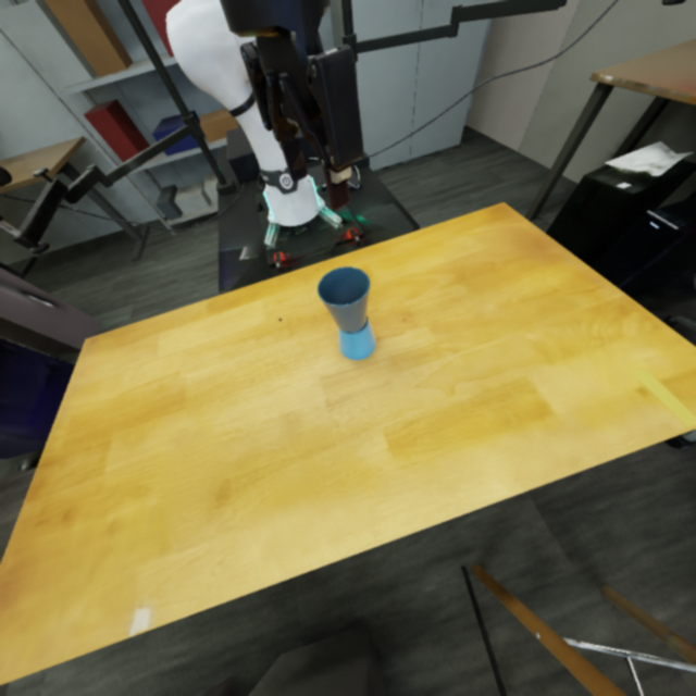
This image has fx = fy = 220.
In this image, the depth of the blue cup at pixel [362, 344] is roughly 41.3 centimeters.
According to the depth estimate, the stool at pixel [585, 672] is 43.7 centimeters from the camera.
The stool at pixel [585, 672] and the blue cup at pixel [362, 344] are 77.5 centimeters apart.
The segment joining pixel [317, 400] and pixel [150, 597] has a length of 35.0 centimeters.
